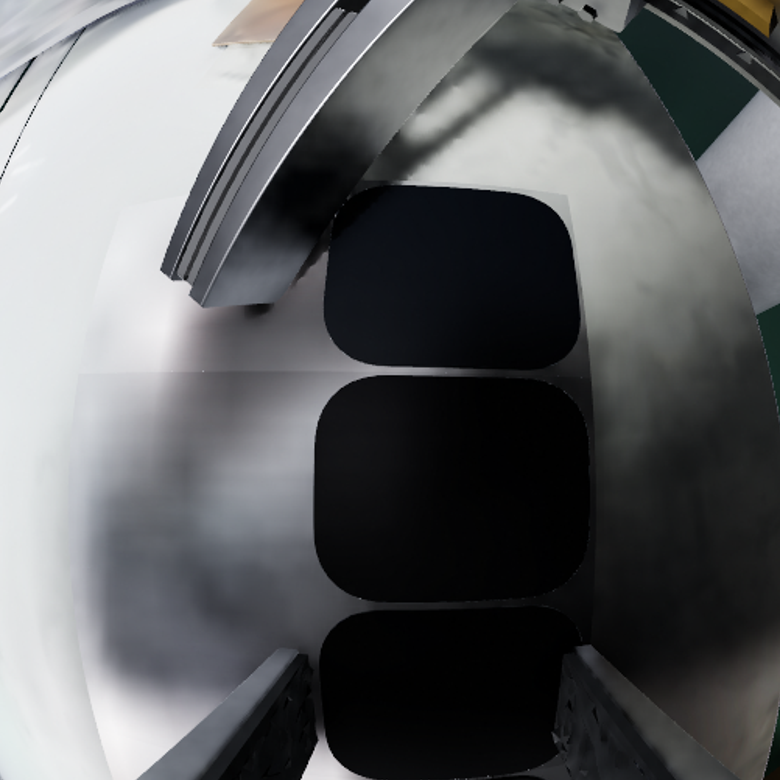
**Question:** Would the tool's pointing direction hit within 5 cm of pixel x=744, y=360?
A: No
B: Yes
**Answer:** A

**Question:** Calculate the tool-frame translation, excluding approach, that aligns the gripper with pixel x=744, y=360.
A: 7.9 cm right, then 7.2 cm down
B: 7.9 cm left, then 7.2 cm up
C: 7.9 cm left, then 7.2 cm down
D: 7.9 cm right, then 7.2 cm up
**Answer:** D

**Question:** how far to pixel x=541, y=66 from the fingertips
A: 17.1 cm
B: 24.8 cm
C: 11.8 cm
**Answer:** A

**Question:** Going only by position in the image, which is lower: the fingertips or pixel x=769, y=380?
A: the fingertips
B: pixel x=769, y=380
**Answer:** A

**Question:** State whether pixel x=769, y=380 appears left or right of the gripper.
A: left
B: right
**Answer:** B

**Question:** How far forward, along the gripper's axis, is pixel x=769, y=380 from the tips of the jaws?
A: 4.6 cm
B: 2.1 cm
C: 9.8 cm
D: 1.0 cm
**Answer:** D

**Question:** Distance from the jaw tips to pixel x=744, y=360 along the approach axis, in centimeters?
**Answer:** 0.9 cm

